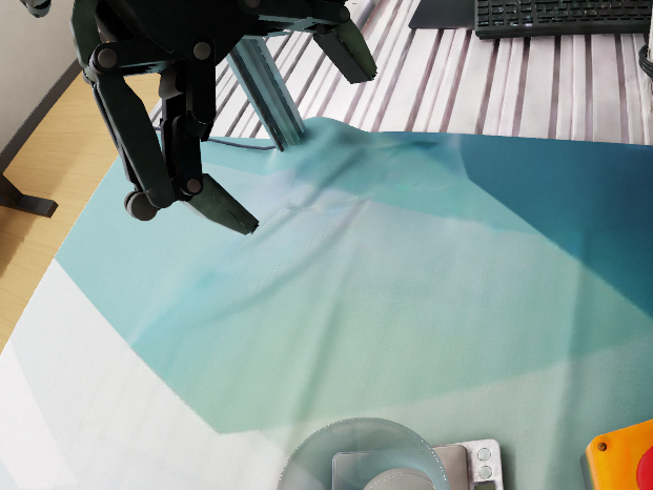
(1) What's the range from the camera to the surface at column 529, row 405?
Solution: 366 mm
(2) Could you estimate how far the surface at column 228, row 109 is from the camera?
Solution: 689 mm
(3) How far from the camera would you say the black keyboard at pixel column 606, row 13 is?
Solution: 541 mm
(4) How far from the camera would you say the surface at column 641, row 371 is?
Solution: 346 mm
(5) For this image, determine the depth of the surface at column 627, row 170.
Solution: 442 mm
(6) I need to know if the surface at column 301, row 237 is closer than 1000 mm to the camera. Yes or no?
Solution: yes
